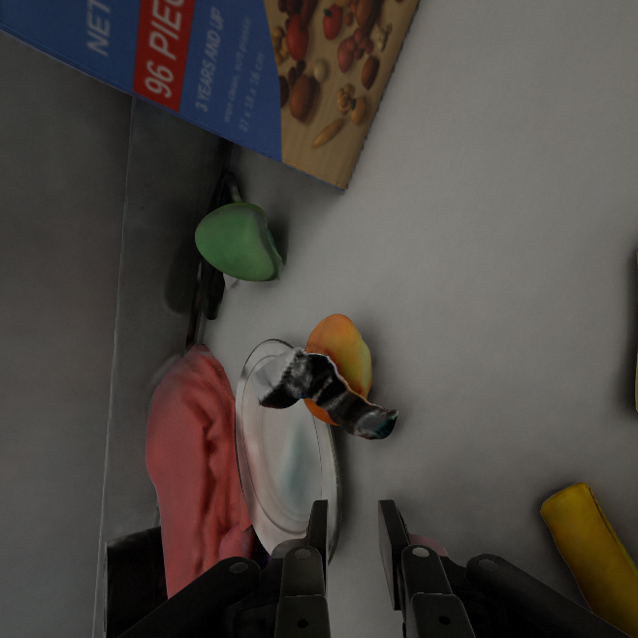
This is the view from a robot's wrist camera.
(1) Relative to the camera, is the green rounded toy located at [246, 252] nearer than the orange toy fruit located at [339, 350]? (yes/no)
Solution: No.
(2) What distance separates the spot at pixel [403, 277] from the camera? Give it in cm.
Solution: 15.6
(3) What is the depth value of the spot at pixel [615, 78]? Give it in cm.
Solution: 9.4
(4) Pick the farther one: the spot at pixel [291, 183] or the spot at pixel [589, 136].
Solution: spot at pixel [291, 183]
